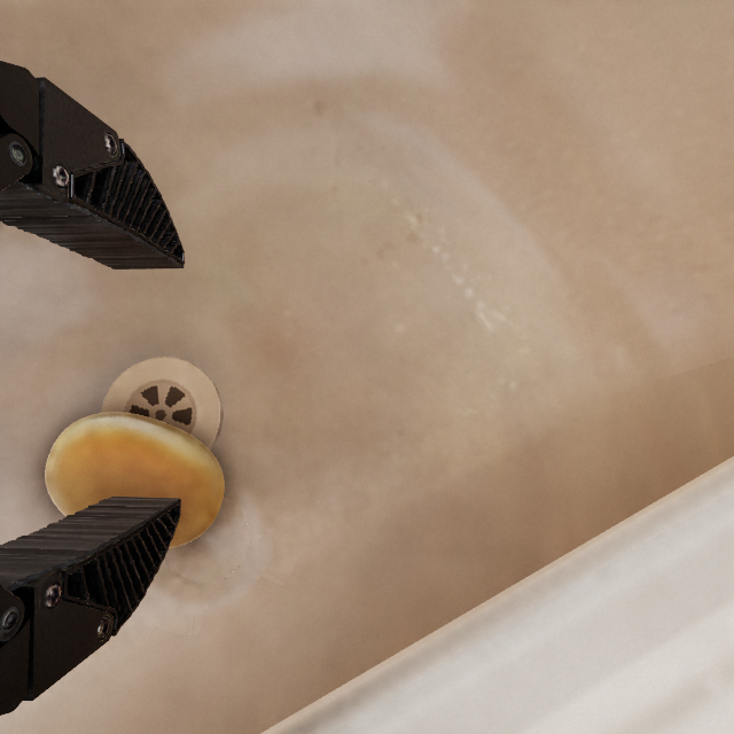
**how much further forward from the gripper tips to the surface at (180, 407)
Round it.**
5 cm

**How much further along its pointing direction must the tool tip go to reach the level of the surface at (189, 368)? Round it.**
6 cm

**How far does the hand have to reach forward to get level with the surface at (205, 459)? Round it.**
4 cm

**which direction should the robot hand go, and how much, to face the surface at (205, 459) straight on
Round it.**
0 cm to the right / 3 cm down

